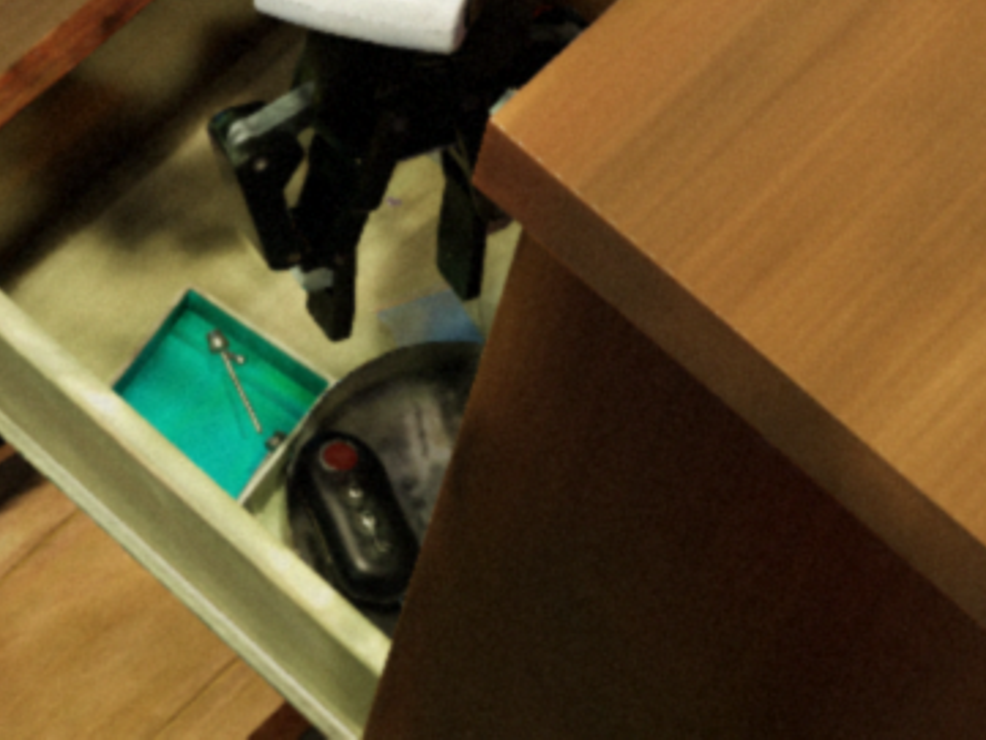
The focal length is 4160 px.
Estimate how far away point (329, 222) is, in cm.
137.7
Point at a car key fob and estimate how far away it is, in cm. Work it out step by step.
Pixel: (340, 481)
Endpoints: (320, 434), (393, 600)
Span in the image = √((393 - 320)² + (600 - 434)²) = 181 px
Actual span ≈ 6.7 cm
Depth = focal length × actual span / span in the image = 4160 × 6.7 / 181 = 154.0 cm
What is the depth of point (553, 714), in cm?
122.8
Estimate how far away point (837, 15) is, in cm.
104.4
